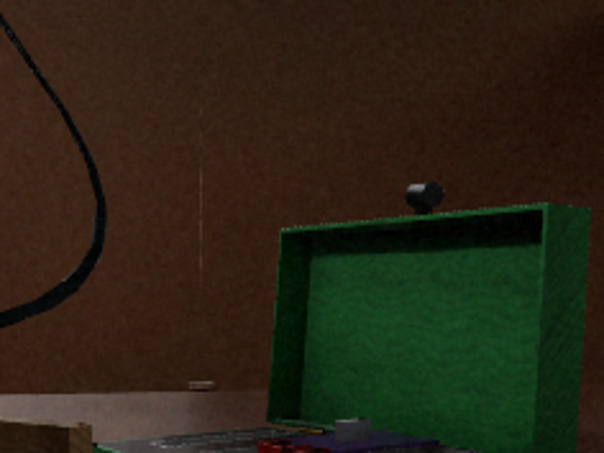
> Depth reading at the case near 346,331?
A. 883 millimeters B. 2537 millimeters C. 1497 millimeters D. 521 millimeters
A
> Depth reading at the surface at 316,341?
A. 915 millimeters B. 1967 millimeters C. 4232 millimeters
A
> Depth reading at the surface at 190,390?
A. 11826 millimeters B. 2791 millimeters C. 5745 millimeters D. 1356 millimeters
D
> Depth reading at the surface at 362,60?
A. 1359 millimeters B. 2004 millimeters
A
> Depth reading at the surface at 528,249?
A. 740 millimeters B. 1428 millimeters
A
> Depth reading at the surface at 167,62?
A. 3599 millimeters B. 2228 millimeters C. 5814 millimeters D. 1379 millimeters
D
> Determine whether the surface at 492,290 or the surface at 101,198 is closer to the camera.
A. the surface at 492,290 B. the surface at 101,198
B
